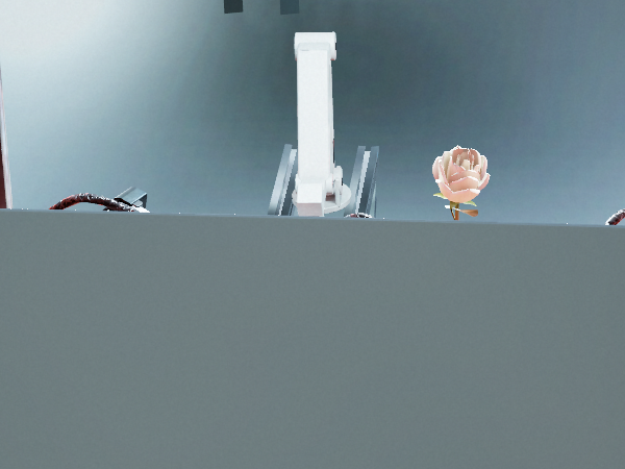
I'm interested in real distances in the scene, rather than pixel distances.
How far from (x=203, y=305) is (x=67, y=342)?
121 millimetres

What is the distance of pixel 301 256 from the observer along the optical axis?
7.923 feet

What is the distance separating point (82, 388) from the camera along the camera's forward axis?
8.226 feet

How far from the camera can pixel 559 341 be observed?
2426mm

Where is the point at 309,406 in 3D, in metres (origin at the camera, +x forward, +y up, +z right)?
(2.490, -0.140, -0.002)

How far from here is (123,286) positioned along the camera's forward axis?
2.45m

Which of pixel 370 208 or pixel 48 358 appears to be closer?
pixel 48 358

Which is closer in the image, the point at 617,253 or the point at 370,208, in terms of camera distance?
the point at 617,253

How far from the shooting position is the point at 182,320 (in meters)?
2.46

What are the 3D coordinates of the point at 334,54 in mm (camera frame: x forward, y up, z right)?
(4099, 241, 30)

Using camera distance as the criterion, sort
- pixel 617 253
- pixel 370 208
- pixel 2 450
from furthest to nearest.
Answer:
pixel 370 208 > pixel 2 450 > pixel 617 253

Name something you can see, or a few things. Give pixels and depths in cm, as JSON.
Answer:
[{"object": "flower", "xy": [459, 167], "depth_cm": 306.8}]

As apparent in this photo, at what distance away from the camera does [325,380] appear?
8.118 feet

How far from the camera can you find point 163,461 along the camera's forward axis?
2535 millimetres

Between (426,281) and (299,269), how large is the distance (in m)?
0.10

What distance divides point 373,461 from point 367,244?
0.682 feet

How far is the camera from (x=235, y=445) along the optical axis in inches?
99.14

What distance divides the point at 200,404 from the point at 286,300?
12.9 centimetres
